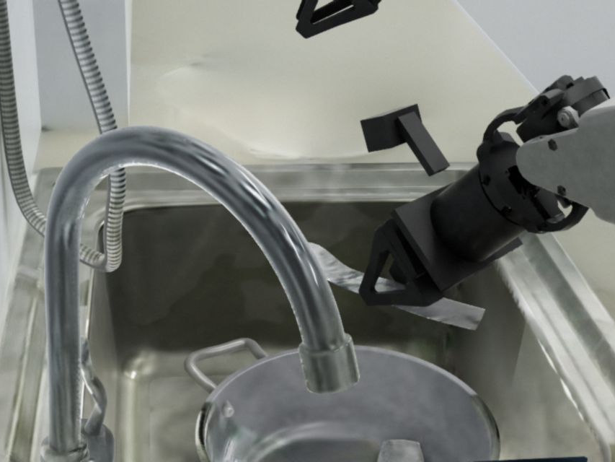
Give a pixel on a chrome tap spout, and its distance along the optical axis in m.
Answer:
(277,236), 0.463 m

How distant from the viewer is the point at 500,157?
0.736 meters

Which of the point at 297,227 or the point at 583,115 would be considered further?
the point at 583,115

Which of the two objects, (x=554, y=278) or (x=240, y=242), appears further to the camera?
(x=240, y=242)

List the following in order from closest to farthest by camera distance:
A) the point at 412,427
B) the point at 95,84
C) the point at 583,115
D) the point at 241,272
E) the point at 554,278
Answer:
the point at 583,115
the point at 95,84
the point at 554,278
the point at 412,427
the point at 241,272

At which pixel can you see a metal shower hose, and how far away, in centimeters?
(9,123), 88.3 centimeters

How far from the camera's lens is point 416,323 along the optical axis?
1.201m

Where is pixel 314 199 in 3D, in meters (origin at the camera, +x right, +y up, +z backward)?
(0.008, 0.033, -1.130)

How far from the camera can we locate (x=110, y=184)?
83.2cm

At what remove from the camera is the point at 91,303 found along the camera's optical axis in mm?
935

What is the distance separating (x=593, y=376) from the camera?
870mm

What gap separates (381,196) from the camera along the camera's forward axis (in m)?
1.143

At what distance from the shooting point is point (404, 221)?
0.752 meters

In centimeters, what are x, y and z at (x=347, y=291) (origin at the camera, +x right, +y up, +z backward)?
(4.4, -6.6, -117.6)

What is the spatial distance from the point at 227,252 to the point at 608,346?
1.381ft

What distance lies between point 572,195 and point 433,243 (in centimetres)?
12.6

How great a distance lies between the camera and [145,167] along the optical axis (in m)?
1.140

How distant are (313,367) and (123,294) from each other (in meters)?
0.684

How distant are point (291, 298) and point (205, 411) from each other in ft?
1.748
